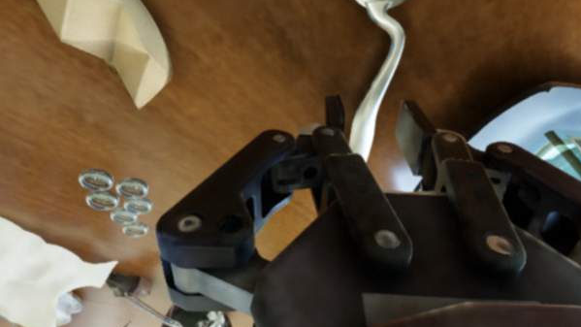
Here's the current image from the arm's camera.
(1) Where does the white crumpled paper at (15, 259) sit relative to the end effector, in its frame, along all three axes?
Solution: Head 24.7 centimetres to the left, 12.6 centimetres down and 1.4 centimetres forward.
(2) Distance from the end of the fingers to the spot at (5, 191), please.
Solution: It's 23.3 centimetres.
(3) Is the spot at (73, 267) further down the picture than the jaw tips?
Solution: Yes.
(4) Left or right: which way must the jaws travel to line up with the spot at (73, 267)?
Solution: Going by the photo, left.
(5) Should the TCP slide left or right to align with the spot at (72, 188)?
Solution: Going by the photo, left.
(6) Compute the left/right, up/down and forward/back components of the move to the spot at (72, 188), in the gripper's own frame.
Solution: In the end effector's own frame, reaching the spot at (72, 188) takes a move of 18.5 centimetres to the left, 6.2 centimetres down and 1.7 centimetres forward.
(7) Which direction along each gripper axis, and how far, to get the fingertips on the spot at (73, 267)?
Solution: Using the gripper's own axes, the move from the fingertips to the spot at (73, 267) is 22.2 centimetres to the left, 15.3 centimetres down and 2.9 centimetres forward.
